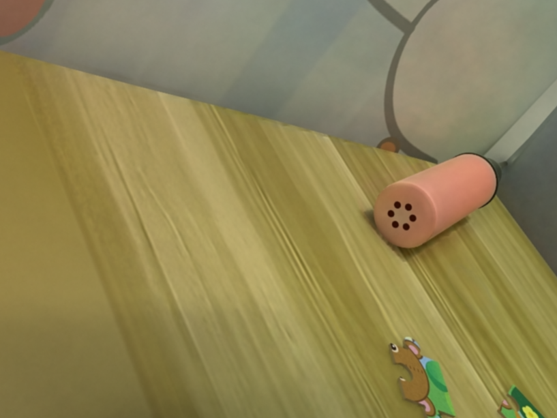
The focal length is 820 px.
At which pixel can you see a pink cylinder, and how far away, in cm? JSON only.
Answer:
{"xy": [425, 215], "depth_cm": 57.6}

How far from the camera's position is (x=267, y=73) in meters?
0.574

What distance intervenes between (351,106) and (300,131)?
0.047 meters

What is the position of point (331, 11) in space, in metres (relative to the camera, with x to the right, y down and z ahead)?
(0.036, -0.132, 0.550)

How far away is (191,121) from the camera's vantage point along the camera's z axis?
21.35 inches

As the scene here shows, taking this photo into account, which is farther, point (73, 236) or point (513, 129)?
point (513, 129)

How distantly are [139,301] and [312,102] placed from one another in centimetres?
27.6

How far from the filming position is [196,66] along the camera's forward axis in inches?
21.24

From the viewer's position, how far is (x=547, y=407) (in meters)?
0.572

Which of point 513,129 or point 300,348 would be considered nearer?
point 300,348

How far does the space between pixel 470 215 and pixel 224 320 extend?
0.373m

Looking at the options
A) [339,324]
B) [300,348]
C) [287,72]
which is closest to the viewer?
[300,348]

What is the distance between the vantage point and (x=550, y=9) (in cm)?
64.8

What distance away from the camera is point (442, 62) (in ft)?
2.116

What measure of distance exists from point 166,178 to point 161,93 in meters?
0.088

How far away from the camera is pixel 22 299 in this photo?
13.79 inches

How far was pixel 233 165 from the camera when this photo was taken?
0.537 metres

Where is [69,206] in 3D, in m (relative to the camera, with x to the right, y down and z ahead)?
(-0.104, -0.001, 0.410)
